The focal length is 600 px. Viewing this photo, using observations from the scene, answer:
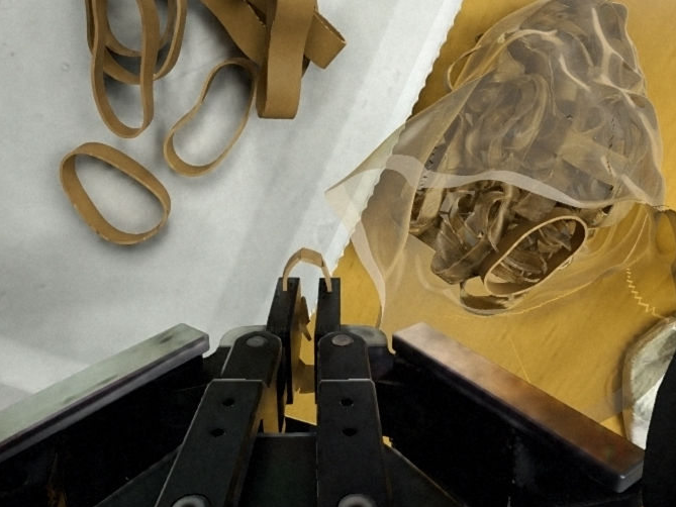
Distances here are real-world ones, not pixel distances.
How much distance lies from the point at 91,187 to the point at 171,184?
3.5cm

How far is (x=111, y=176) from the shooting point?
263mm

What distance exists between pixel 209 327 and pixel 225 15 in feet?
0.472

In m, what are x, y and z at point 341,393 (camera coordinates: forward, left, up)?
(0.121, -0.001, -0.028)

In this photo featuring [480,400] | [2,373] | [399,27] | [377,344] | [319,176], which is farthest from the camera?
[2,373]

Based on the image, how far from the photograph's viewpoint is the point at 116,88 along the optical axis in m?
0.248

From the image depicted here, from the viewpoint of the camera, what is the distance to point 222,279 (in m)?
0.283

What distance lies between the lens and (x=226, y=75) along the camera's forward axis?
0.247 metres

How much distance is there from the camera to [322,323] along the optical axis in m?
0.161

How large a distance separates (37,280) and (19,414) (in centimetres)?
18.5

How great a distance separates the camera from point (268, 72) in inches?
8.23

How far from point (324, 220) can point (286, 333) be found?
0.376ft

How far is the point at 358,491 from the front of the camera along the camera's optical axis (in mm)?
97

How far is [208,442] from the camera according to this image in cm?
10.7

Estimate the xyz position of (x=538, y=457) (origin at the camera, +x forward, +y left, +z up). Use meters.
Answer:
(0.110, -0.036, -0.037)

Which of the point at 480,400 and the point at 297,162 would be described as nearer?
the point at 480,400

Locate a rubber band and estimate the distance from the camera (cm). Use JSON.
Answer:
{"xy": [271, 92], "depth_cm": 21.2}

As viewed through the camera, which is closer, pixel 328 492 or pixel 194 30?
pixel 328 492
